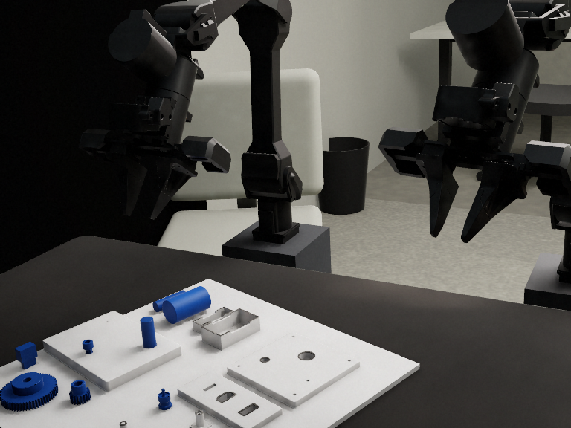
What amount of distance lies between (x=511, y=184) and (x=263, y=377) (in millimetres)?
346

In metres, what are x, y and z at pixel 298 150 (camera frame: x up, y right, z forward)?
(0.208, 0.043, 2.424)

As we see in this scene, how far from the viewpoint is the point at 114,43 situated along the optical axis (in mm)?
852

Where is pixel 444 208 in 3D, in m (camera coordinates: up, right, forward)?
(0.005, 0.153, 0.714)

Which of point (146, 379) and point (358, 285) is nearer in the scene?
point (146, 379)

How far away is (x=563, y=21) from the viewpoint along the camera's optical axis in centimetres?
72.5

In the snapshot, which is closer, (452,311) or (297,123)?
(452,311)

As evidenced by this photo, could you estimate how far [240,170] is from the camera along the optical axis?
96.57 inches

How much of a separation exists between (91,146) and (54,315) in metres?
0.274

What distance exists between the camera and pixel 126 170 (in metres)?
0.905

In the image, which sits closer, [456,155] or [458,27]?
[458,27]

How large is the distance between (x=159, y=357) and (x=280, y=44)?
1.815 ft

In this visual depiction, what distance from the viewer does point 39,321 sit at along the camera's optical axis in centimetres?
102.7

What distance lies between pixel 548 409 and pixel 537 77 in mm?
345

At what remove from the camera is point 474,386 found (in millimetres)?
817

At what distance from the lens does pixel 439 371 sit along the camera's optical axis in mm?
851

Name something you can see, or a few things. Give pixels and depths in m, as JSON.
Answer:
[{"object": "large blue cylinder", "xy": [192, 303], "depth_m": 0.986}, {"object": "small blue gear", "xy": [79, 387], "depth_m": 0.811}, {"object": "large blue gear", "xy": [33, 383], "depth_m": 0.823}]

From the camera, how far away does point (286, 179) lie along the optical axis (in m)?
1.207
